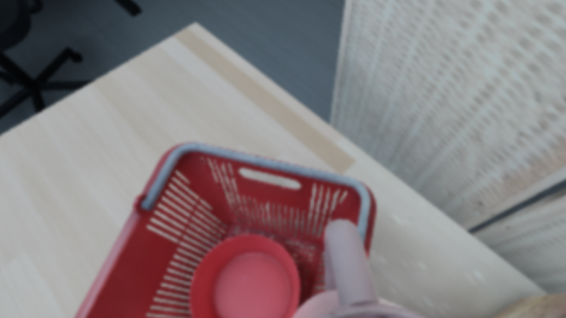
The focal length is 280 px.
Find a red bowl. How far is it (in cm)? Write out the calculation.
Position in the image: (233, 306)
Opposite edges: (190, 293), (300, 293)
Span in pixels = 300 - 190 = 110 px
Physical span: about 11.8 cm
Depth = focal length * physical span / span in pixels = 280 * 11.8 / 110 = 30.0 cm
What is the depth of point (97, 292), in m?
0.21
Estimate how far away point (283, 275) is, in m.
0.34
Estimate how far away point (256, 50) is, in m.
1.64
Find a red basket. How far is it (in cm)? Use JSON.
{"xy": [140, 258], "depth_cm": 24.5}
